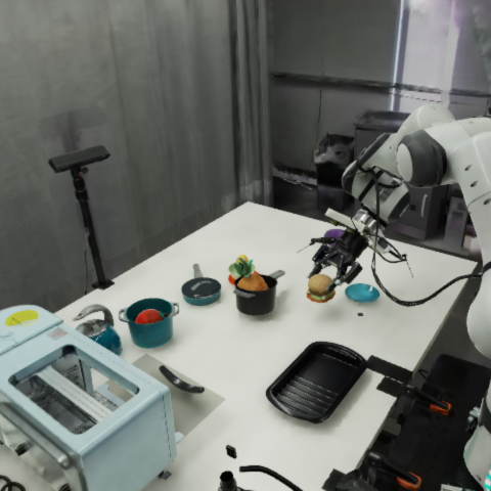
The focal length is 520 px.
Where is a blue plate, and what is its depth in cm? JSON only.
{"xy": [361, 292], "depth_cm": 151.6}
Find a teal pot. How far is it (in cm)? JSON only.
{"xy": [162, 335], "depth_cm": 128.1}
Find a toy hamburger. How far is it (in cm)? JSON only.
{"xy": [319, 281], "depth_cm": 135.7}
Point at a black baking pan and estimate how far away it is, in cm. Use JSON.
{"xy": [303, 383], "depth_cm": 118.6}
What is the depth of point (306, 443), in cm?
103.8
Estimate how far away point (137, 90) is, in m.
2.17
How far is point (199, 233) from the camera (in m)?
1.85
